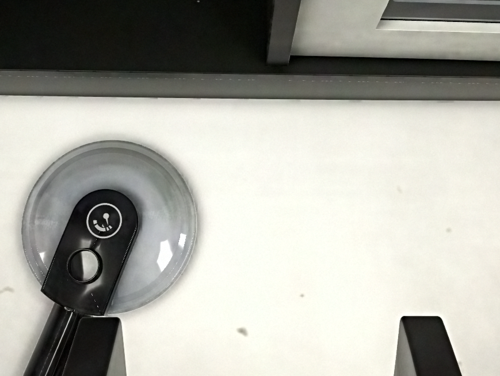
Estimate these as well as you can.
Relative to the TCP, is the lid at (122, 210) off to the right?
no
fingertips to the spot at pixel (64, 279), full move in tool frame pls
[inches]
5.2 inches to the left, 7.7 inches down and 12.1 inches forward
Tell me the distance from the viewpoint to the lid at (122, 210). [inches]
around 19.8 inches
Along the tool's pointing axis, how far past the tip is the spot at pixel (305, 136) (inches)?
around 15.5 inches
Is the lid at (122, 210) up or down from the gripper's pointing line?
down
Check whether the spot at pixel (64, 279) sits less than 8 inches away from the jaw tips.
no
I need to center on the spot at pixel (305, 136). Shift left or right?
right
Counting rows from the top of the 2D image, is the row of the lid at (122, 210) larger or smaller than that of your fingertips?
smaller
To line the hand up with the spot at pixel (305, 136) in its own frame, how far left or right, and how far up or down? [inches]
1.8 inches to the right and 4.8 inches down
